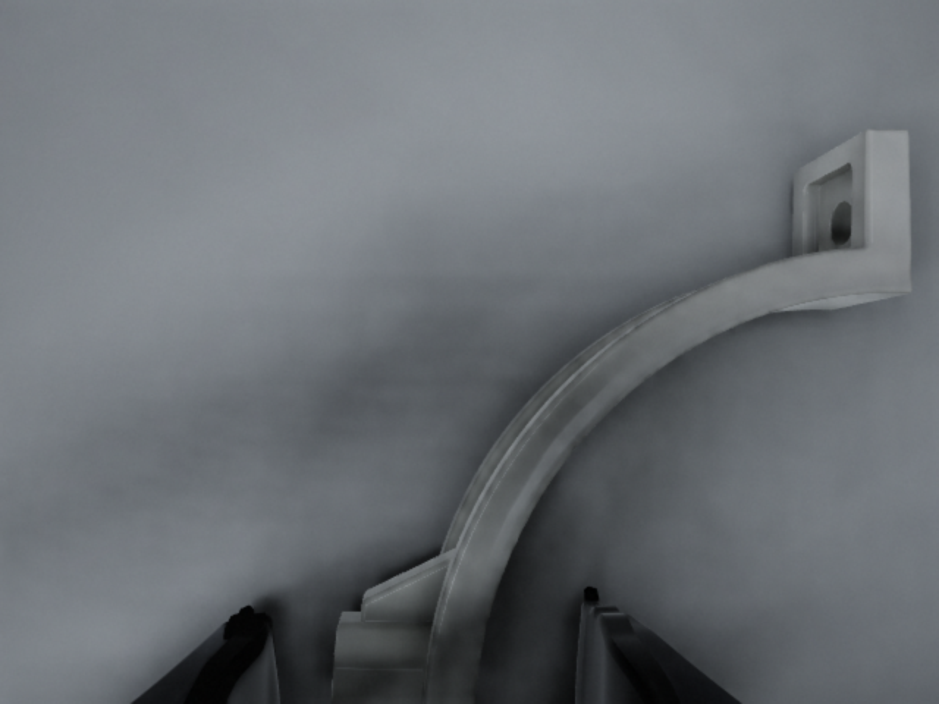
With respect to the gripper tips, the lateral displacement of the surface at (107,330) is 43 millimetres to the left.
To line up with the surface at (236,3), the gripper must shift left.
The remaining forward travel before the fingers are even with the surface at (342,517) is 7 millimetres.
Looking down the gripper's axis, the fingertips are behind the surface at (236,3) by 27 millimetres.
The approach depth from the fingertips to the surface at (107,330) is about 14 millimetres.
Pointing the fingers straight at the surface at (342,517) calls for a shift of 10 millimetres to the left and 17 millimetres up.
